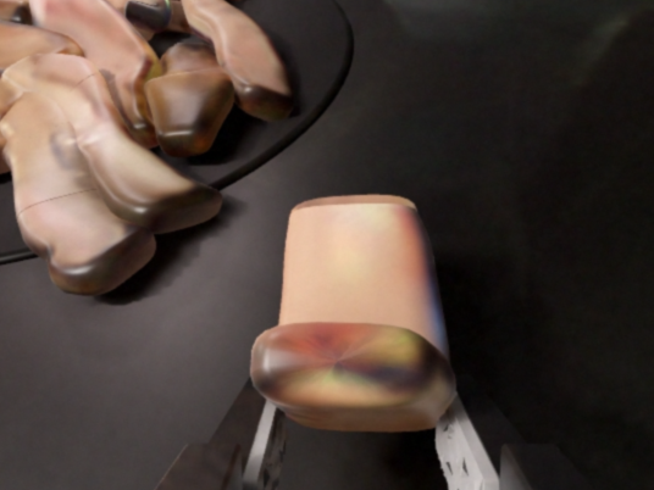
Q1. In terms of distance to the camera, which is greater: the meat strip at [339, 261] or the spot at [322, 396]?
A1. The meat strip at [339, 261] lies farther out.

Q2. Could you work out the distance between the meat strip at [339, 261] and the spot at [312, 361]?
A2. Just about 2.2 inches.

Q3. Estimate, in the real 3D scene, the distance from the spot at [45, 93] to the spot at [262, 84].
A3. Approximately 3.4 inches.

Q4. depth from camera for the spot at [219, 185]
A4. Estimated at 9.1 inches.

Q5. Along the viewing direction, how far away is the spot at [464, 144]?
A5. 9.7 inches, roughly.

Q6. The spot at [262, 84] is how far from the camera?
A6. Close to 9.9 inches.

